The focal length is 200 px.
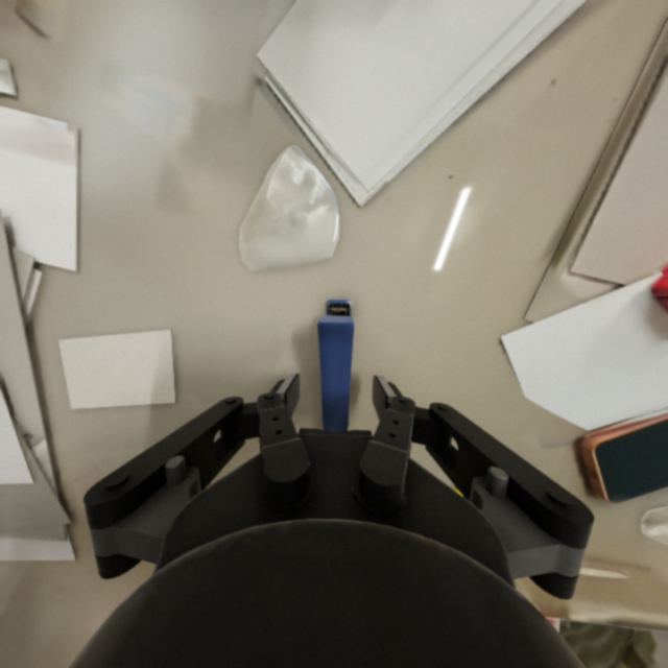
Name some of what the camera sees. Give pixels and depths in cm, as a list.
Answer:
- mobile phone [614,454]: 17.7 cm
- blue stapler [336,350]: 12.4 cm

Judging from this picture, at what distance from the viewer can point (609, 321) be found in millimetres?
160

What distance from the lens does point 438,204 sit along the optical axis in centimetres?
15.3

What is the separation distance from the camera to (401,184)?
0.496ft

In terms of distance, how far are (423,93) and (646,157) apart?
0.167m

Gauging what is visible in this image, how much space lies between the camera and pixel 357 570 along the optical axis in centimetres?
2.0

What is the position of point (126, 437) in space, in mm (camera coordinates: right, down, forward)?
(-205, 103, 193)

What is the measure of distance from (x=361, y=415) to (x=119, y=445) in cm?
24.2

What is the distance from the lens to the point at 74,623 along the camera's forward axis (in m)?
0.239

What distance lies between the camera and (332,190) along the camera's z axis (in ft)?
0.494

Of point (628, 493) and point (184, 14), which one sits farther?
point (628, 493)

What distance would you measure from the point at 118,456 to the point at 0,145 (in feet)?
0.893

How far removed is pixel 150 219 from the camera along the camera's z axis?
0.158 meters

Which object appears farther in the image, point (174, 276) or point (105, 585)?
point (105, 585)

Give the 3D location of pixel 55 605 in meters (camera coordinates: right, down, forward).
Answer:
(-0.333, 0.326, 0.234)

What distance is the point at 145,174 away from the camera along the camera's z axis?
15.2cm

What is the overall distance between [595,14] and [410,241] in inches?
7.22
